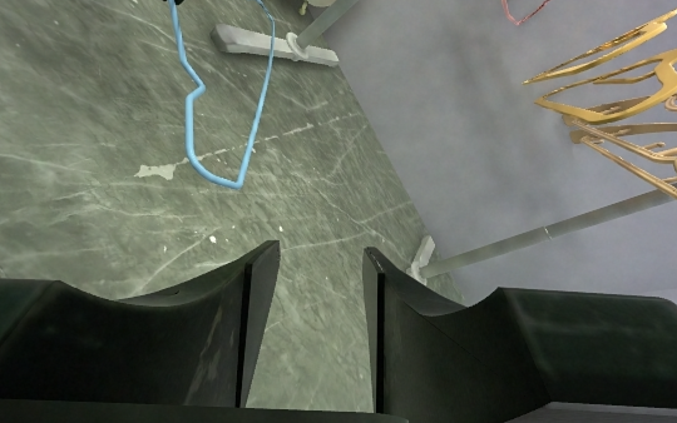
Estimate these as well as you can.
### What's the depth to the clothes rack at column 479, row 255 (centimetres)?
52.4 cm

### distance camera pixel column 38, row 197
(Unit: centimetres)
20.0 cm

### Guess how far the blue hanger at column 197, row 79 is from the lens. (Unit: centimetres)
18.0 cm

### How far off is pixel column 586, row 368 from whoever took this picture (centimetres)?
2.9 cm

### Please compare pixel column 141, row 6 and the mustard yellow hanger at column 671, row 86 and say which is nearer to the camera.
the mustard yellow hanger at column 671, row 86

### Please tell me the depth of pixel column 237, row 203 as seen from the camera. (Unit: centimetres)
33.3 cm

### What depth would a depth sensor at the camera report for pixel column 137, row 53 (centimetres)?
29.4 cm

